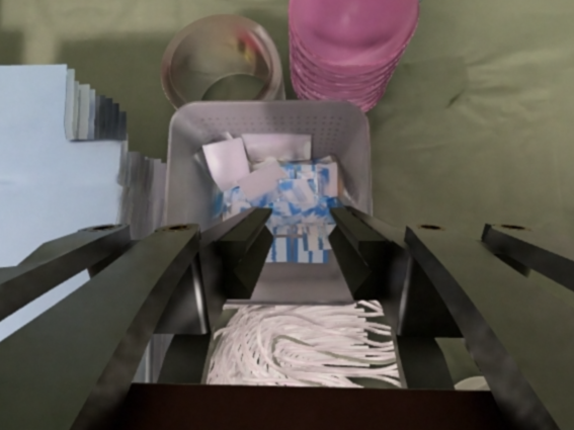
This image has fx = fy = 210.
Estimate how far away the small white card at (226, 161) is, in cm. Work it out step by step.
Physical size ≈ 4.2 cm
Endpoints: (221, 140), (233, 188)
Apparent size = √((233 − 221)² + (188 − 140)²) = 49 px
Distance from the camera = focal length × physical size ÷ apparent size = 210 × 4.2 ÷ 49 = 18.0 cm
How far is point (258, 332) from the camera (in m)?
0.170
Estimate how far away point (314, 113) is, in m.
0.148
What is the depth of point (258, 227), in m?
0.078
